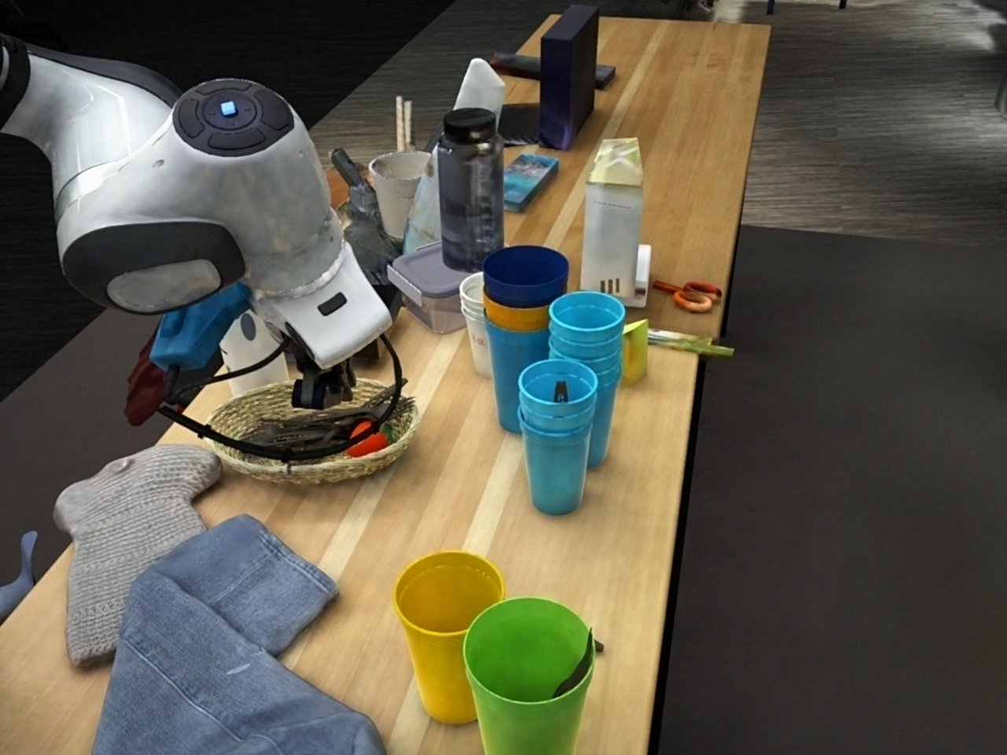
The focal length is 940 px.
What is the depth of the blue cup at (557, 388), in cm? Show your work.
Physical size ≈ 7.3 cm
Edge pixels: (520, 388), (597, 388)
Apparent size = 597 − 520 = 77 px
Distance from the camera = focal length × physical size / apparent size = 940 × 7.3 / 77 = 89.1 cm
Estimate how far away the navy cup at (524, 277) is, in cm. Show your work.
Physical size ≈ 8.8 cm
Edge pixels: (483, 277), (567, 277)
Apparent size = 567 − 483 = 84 px
Distance from the camera = focal length × physical size / apparent size = 940 × 8.8 / 84 = 98.5 cm
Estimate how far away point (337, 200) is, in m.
1.98
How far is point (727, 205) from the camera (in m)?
1.57
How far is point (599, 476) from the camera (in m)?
1.02
